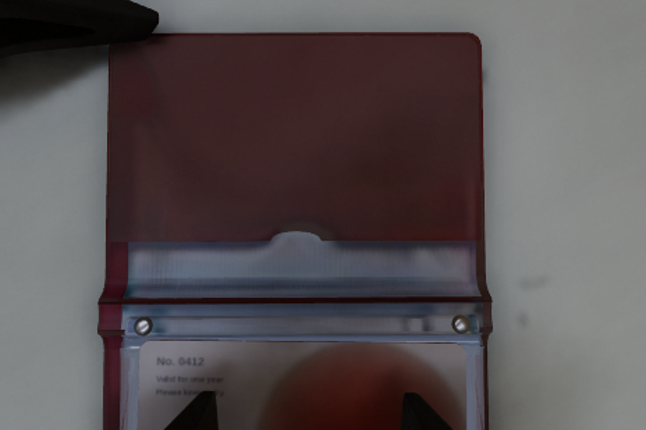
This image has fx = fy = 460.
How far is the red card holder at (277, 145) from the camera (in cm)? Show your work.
Physical span ≈ 10.7 cm
Edge pixels: (105, 244), (485, 244)
Apparent span = 485 - 105 = 380 px
Depth = focal length · physical span / apparent span = 460 · 10.7 / 380 = 13.0 cm
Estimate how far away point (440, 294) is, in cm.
12.5
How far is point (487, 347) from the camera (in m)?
0.131
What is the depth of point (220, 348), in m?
0.119
